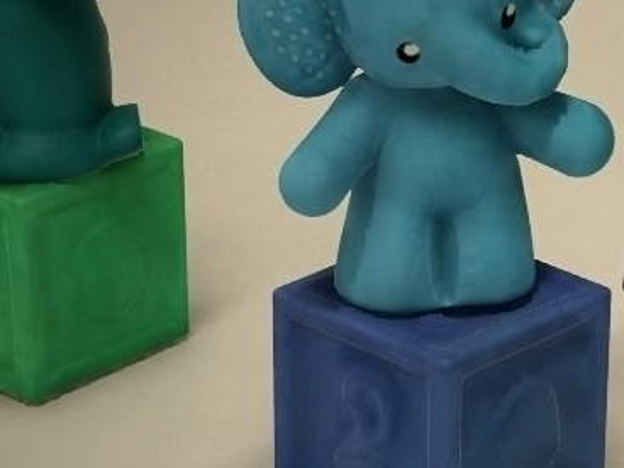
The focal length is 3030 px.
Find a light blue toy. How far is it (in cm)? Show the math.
Pixel: (482, 87)
Edges: (288, 156), (610, 156)
Span in pixels = 610 − 288 = 322 px
True span ≈ 7.0 cm
Distance from the camera = focal length × true span / span in pixels = 3030 × 7.0 / 322 = 65.9 cm
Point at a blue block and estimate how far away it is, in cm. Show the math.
Pixel: (443, 389)
Edges: (273, 421), (606, 421)
Span in pixels = 606 − 273 = 333 px
True span ≈ 7.4 cm
Distance from the camera = focal length × true span / span in pixels = 3030 × 7.4 / 333 = 67.3 cm
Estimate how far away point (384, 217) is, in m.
0.64
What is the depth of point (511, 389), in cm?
64.8
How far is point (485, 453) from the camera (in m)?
0.65
